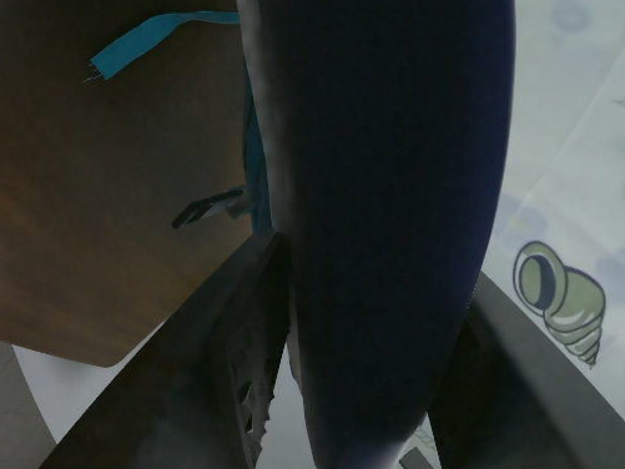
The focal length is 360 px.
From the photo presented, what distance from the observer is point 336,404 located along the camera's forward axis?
4.3 cm

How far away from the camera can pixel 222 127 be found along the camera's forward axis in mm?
363

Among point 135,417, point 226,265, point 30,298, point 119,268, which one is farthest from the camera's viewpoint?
point 119,268

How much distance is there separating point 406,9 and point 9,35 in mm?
263

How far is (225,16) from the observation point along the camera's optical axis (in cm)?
22.9

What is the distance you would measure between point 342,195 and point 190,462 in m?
0.031

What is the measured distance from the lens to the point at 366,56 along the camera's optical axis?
0.031 m

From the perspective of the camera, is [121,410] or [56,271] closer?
[121,410]

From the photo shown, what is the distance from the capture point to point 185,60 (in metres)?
0.274

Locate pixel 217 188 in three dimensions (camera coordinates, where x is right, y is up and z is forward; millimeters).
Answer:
(-114, 55, 426)

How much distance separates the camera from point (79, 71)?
211 mm

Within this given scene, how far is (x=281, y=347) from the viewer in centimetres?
7.0

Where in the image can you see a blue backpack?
(377, 314)

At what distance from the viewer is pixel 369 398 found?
3.9 centimetres

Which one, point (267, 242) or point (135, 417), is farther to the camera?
point (267, 242)

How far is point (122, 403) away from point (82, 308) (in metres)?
0.440

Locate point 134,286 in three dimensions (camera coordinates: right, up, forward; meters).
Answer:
(-0.228, -0.064, 0.425)

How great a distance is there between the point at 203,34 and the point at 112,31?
8.1 cm
